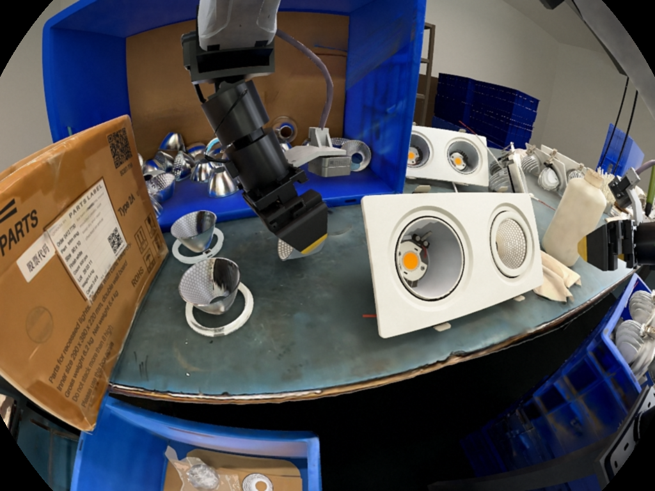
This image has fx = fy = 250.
[request] Compute the depth of the cream cloth @ (556, 290) in camera coordinates. Tell me briefly.
[reply] 11.7 inches.
[request] Which has the larger depth value, the brown cardboard box @ (84, 274) or the white fixture @ (430, 150)? Answer in a sentence.
[reply] The white fixture sits farther back.
[request] Tell me the distance from the viewpoint to the spot at pixel (252, 13). Answer in a sentence.
[reply] It's 4.3 inches away.
